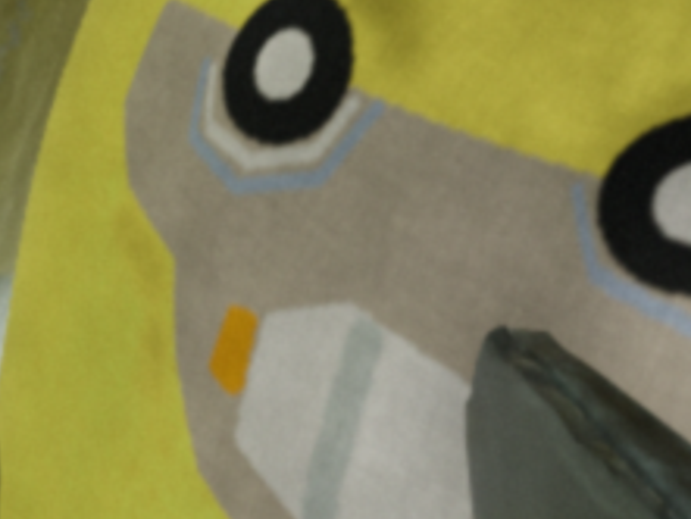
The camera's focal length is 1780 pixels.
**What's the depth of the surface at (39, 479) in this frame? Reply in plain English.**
Seen from the camera, the surface at (39, 479) lies at a depth of 0.210 m.

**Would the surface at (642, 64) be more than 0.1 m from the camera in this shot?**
yes

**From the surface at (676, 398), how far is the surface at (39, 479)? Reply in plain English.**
The actual distance between the surface at (676, 398) and the surface at (39, 479) is close to 0.080 m.

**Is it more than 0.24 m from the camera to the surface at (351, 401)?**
no

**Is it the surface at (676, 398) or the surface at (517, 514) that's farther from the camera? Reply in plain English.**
Comparing the surface at (676, 398) with the surface at (517, 514), the object at greater depth is the surface at (676, 398).

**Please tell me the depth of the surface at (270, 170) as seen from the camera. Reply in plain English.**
The camera is separated from the surface at (270, 170) by 0.177 m.

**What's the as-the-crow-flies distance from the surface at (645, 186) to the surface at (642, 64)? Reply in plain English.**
A string stretched from the surface at (645, 186) to the surface at (642, 64) would measure 0.011 m.

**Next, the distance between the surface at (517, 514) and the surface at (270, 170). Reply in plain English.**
The surface at (270, 170) lies at a distance from the surface at (517, 514) of about 0.052 m.

